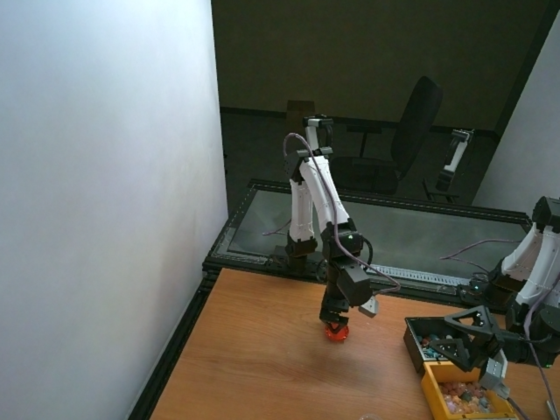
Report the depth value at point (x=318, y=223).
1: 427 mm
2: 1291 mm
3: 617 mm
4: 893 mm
2
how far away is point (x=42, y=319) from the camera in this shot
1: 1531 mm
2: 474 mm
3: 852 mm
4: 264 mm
2
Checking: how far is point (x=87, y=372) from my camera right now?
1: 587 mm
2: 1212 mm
1
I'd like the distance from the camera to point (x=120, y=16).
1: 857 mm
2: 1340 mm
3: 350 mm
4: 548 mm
4
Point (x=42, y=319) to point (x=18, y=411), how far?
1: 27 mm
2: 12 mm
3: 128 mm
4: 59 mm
3
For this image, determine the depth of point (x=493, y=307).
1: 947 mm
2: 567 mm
1
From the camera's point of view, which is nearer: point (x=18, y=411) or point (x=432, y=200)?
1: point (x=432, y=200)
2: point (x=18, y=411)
2
